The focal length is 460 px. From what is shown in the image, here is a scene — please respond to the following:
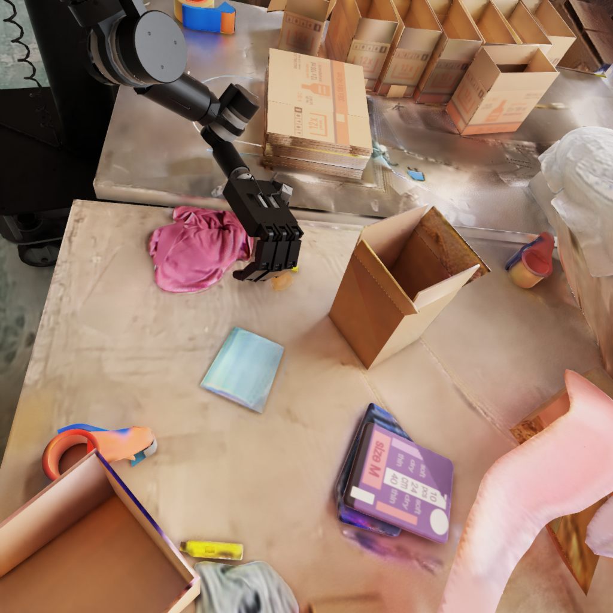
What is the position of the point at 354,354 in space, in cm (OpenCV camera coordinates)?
(10.2, 10.2, 97.9)

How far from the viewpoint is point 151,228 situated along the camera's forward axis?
101.6 centimetres

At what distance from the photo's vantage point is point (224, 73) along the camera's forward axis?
125.3 cm

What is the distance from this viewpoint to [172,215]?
104.5cm

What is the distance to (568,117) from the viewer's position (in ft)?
4.985

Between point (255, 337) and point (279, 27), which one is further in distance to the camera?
point (279, 27)

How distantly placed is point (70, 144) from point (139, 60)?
96.5cm

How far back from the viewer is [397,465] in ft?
2.806

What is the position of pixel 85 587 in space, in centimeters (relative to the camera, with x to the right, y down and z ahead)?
(-33.2, 42.3, 69.0)

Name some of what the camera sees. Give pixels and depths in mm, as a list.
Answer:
- purple pack [392,472]: 847 mm
- tall open carton [392,296]: 771 mm
- pink foam sheet [509,506]: 652 mm
- pink cloth [211,243]: 1003 mm

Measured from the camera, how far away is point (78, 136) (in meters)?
1.421

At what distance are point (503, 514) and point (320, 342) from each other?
46.6cm

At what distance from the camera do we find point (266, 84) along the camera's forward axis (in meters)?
1.193

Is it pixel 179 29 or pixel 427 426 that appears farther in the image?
pixel 427 426

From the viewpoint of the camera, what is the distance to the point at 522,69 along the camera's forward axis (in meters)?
1.342

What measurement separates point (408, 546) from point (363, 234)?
22.09 inches

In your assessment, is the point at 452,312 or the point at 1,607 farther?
the point at 452,312

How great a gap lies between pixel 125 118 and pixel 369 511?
102.1cm
